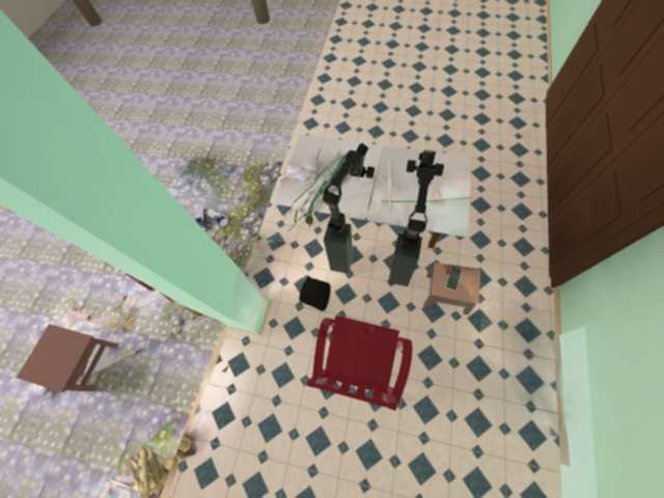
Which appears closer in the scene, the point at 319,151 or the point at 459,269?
the point at 459,269

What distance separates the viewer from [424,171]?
151.1 centimetres

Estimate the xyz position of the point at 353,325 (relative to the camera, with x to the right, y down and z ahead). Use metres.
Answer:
(0.128, 0.460, 1.928)

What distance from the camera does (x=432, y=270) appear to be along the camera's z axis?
7.079ft

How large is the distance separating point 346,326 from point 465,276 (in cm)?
82.4

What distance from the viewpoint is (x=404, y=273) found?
207.9 centimetres

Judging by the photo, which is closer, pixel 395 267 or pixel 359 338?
pixel 359 338

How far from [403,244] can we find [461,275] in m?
0.487

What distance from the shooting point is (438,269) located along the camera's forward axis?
206.4 cm

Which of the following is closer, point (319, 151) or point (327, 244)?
point (327, 244)

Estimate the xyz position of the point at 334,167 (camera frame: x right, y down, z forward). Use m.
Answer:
(0.017, -0.541, 2.123)

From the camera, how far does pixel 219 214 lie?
275.6 centimetres

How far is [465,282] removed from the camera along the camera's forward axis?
2017mm

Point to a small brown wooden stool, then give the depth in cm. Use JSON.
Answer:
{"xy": [471, 286], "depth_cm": 200.4}

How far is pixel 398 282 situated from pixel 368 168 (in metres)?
0.873

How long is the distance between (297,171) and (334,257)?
0.634 m

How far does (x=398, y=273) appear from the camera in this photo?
6.890 feet

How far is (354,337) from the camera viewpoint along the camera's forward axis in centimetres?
189.8

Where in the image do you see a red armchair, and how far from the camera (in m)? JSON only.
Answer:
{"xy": [348, 352], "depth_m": 1.866}
